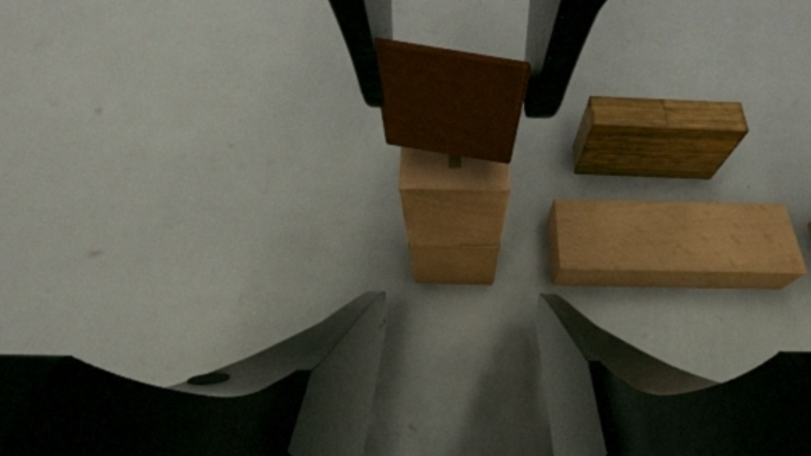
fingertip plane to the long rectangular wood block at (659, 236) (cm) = 3.3
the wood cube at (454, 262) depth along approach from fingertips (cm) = 1.7
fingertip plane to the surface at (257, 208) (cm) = 5.2
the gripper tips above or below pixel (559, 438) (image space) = above
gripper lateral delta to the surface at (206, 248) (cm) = 9.9 left
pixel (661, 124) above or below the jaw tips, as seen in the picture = above
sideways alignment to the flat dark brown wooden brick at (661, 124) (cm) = 7.5 right
